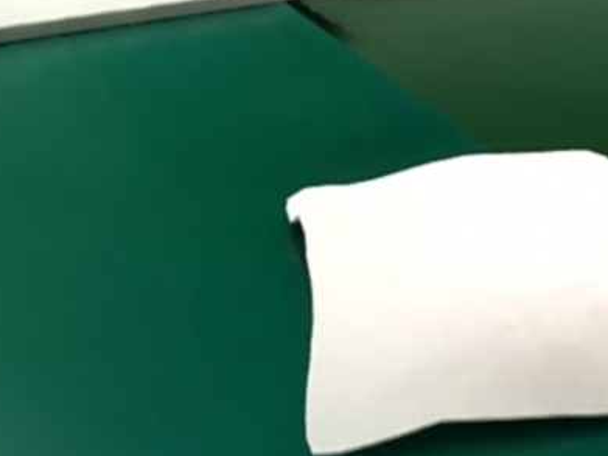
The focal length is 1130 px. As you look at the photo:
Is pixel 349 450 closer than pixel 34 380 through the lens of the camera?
Yes

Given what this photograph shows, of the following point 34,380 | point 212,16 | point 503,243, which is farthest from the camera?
point 212,16

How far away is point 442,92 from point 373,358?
145 millimetres

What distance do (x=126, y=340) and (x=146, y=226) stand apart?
36 mm

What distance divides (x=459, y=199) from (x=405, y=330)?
0.126 ft

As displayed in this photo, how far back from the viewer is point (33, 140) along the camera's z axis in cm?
23.5

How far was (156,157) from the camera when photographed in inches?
8.86

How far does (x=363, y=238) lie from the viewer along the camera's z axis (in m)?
0.177

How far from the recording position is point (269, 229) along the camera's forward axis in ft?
0.643

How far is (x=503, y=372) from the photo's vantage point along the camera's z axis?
14.4 centimetres

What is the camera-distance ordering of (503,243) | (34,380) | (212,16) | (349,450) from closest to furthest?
(349,450)
(34,380)
(503,243)
(212,16)

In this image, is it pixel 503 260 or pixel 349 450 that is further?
pixel 503 260

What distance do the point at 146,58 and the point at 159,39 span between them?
0.047 ft

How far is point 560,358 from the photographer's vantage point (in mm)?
146

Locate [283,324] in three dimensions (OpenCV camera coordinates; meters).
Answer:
(-0.003, 0.014, 0.169)

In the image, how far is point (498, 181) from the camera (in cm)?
20.0

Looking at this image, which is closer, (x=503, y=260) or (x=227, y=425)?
(x=227, y=425)

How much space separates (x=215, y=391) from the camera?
0.507 ft

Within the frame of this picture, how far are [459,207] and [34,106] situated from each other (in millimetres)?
108

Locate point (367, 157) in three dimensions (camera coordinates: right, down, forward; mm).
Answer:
(13, -14, 221)

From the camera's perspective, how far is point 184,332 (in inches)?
6.62

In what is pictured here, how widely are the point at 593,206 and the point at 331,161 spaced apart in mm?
53

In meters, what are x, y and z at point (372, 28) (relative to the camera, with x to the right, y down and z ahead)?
(0.020, -0.059, 0.336)
